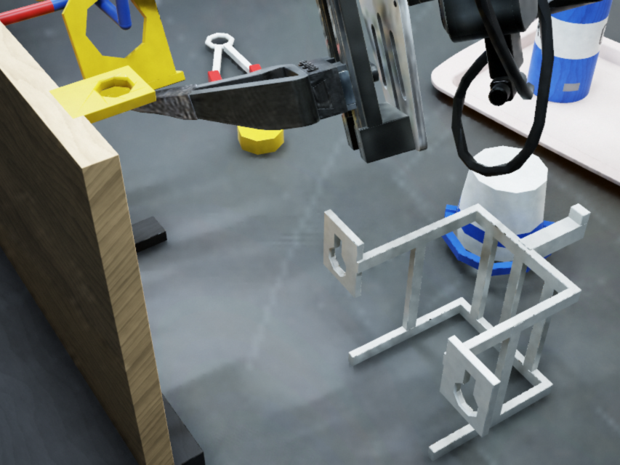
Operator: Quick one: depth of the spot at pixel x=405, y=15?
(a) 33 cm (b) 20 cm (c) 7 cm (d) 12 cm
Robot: (a) 33 cm
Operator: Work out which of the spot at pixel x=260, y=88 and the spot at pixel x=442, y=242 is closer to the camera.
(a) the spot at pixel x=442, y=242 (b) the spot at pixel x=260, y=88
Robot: (b) the spot at pixel x=260, y=88
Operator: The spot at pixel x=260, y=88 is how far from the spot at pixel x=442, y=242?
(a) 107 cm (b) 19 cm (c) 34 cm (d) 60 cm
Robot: (b) 19 cm
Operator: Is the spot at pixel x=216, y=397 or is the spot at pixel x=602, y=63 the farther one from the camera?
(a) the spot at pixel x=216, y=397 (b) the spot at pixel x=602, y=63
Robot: (b) the spot at pixel x=602, y=63
